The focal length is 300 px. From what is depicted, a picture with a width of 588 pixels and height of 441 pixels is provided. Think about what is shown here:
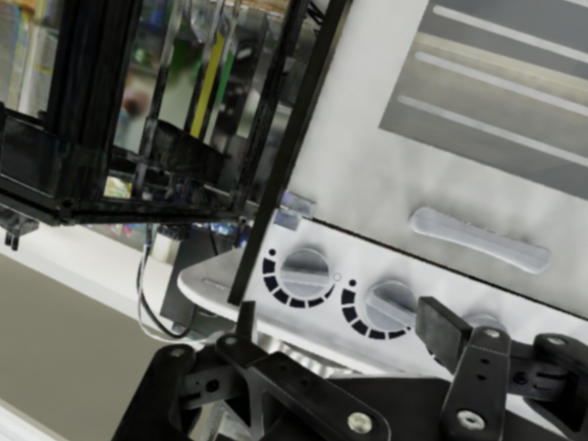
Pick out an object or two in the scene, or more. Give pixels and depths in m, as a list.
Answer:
- hob knob (386, 296): 0.232 m

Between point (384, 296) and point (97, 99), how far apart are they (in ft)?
0.82

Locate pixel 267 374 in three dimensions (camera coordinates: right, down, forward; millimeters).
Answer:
(-8, 46, 80)

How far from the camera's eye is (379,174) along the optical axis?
0.25 meters

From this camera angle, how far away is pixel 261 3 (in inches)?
30.78

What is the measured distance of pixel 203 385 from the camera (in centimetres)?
9.6

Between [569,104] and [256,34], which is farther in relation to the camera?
[256,34]

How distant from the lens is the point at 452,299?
241 mm

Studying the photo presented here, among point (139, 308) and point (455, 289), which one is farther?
point (139, 308)

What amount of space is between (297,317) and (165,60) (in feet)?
0.89

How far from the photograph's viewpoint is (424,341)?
14.7 centimetres

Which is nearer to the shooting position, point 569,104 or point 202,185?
point 569,104

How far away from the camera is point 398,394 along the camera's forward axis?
0.08 meters

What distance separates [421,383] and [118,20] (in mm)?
268

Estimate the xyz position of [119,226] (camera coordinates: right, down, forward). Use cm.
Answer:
(-39.0, 2.9, 64.3)

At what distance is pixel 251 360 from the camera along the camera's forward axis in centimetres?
9.2

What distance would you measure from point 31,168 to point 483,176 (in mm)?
320

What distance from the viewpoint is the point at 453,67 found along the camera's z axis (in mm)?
256
